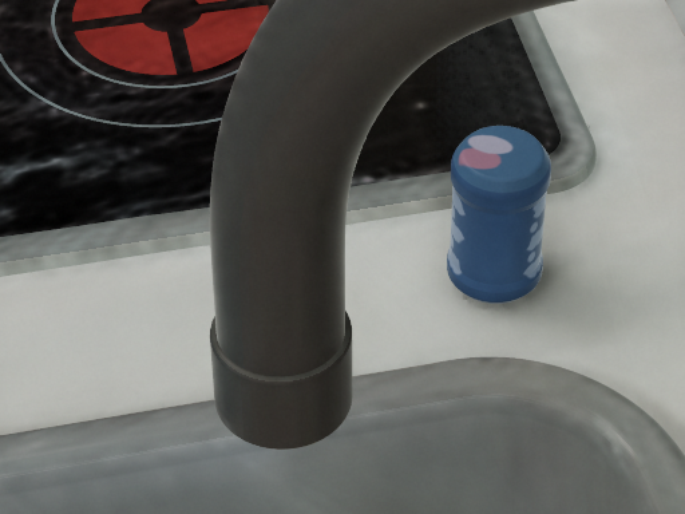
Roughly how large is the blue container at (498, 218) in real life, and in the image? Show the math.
True size: about 4.0 cm
Edge pixels: (495, 303), (502, 125)
Size in the image = sqrt((502 - 495)^2 + (303 - 125)^2) = 178 px
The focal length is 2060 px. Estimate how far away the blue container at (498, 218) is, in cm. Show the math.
Depth = focal length * true size / size in the image = 2060 * 4.0 / 178 = 46.3 cm
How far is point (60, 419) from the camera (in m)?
0.44
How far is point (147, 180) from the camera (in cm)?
48.5
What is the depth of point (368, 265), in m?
0.47
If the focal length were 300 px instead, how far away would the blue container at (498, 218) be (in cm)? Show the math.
Depth = focal length * true size / size in the image = 300 * 4.0 / 178 = 6.7 cm
